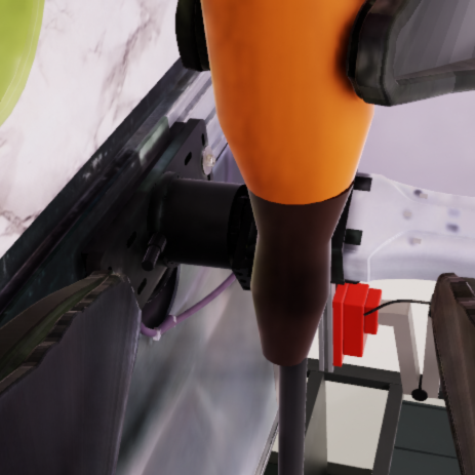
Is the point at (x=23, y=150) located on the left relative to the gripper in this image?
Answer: yes
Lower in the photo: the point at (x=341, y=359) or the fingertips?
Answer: the point at (x=341, y=359)
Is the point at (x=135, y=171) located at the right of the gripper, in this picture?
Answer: no
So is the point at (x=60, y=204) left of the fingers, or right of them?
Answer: left
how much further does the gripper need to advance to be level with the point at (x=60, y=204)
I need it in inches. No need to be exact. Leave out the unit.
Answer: 9
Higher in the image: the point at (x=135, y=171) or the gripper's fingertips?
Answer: the point at (x=135, y=171)
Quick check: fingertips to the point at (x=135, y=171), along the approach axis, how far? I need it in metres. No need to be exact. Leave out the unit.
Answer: 0.29
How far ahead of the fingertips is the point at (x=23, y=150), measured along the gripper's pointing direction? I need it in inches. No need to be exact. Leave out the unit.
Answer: 9
